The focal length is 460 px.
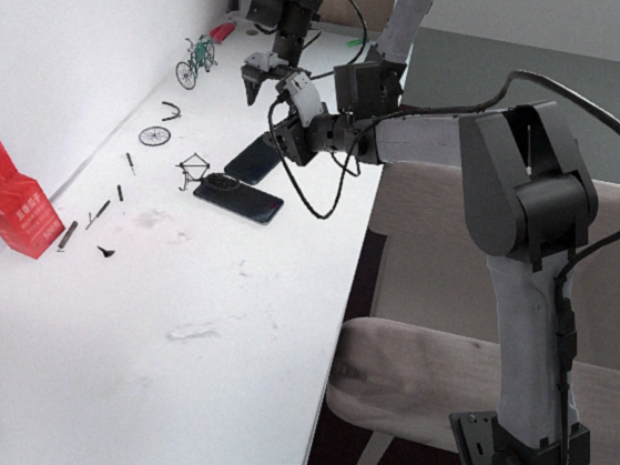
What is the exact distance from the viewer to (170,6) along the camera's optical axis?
3.545 feet

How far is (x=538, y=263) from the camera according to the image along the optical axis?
1.335 ft

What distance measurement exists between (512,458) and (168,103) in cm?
96.4

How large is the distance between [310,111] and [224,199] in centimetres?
26.1

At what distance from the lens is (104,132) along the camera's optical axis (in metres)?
0.970

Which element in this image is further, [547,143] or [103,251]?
[103,251]

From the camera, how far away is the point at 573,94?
299 millimetres

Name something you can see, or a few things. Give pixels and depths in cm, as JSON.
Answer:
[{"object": "green model bicycle", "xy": [197, 51], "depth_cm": 111.0}, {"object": "large black phone", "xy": [240, 167], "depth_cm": 94.1}, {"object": "red packet", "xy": [39, 222], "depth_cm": 74.4}]

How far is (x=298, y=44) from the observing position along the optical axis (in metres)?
0.863

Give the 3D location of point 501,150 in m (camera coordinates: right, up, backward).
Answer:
(0.160, 0.069, -0.394)

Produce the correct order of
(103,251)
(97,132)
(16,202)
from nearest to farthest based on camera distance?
1. (16,202)
2. (103,251)
3. (97,132)

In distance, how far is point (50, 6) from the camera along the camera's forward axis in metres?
0.726

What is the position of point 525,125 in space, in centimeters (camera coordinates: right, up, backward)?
(20.2, 10.0, -44.3)

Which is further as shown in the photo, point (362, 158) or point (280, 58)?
point (280, 58)

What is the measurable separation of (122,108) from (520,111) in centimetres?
85.0

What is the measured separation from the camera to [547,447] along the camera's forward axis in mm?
455

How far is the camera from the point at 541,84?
1.036 feet

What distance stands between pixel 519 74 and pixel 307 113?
0.414 metres
